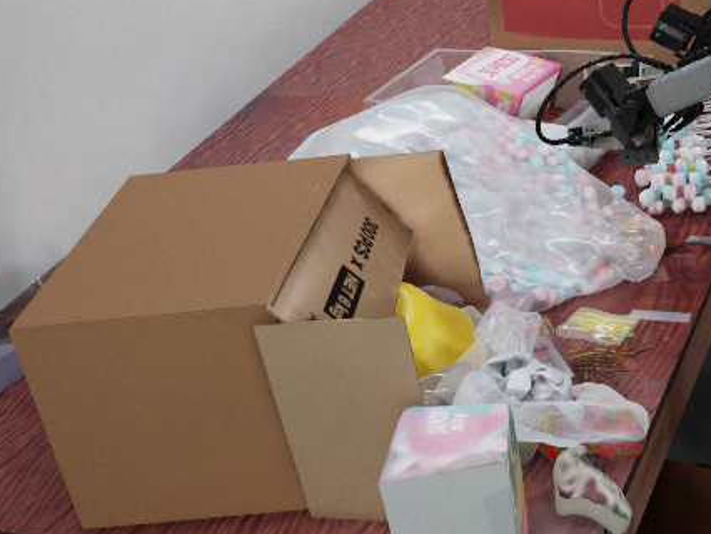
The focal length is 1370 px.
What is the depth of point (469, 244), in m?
2.071
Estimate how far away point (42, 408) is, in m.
1.732
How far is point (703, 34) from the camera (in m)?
2.299
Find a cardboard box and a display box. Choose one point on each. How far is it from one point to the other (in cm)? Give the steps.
Cardboard box: pixel (181, 352), depth ≈ 169.1 cm
Display box: pixel (446, 496), depth ≈ 156.0 cm
Offset across the image ≈ 36.7 cm
Depth offset = 169.1 − 156.0 = 13.1 cm
Total distance = √(offset across the image² + depth offset²) = √(36.7² + 13.1²) = 39.0 cm
